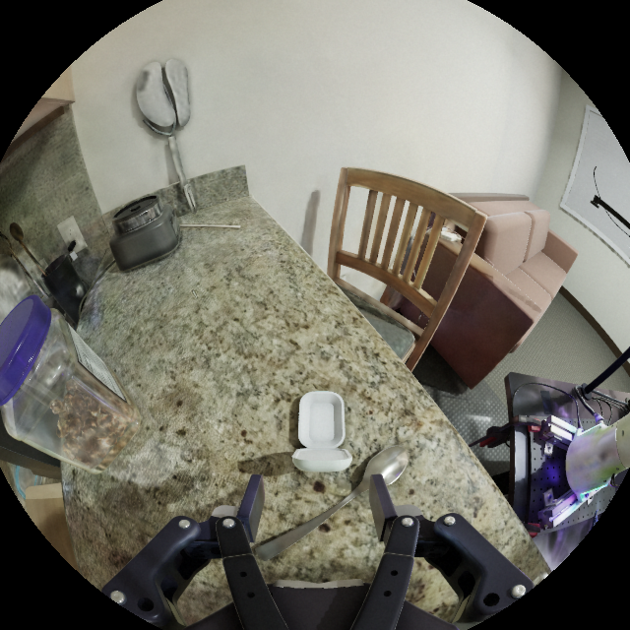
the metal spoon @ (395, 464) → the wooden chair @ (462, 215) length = 58 centimetres
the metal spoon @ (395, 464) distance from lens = 18 centimetres
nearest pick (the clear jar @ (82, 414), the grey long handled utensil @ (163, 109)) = The clear jar
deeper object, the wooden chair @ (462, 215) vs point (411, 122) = Point (411, 122)
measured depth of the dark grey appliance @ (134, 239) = 38 centimetres
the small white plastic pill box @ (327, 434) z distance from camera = 22 centimetres
